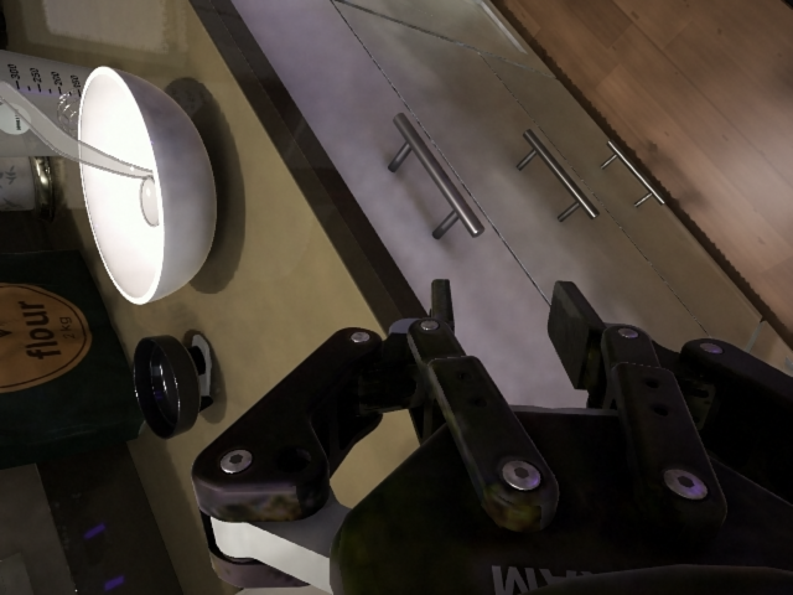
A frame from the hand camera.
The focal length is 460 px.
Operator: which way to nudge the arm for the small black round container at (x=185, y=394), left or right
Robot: left
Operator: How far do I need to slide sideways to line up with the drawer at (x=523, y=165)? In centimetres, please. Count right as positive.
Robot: 8.8
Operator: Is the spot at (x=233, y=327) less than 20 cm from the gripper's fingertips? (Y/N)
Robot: N
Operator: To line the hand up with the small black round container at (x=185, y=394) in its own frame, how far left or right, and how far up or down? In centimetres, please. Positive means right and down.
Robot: -22.6, 16.4
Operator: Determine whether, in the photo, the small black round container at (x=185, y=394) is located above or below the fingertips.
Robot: below
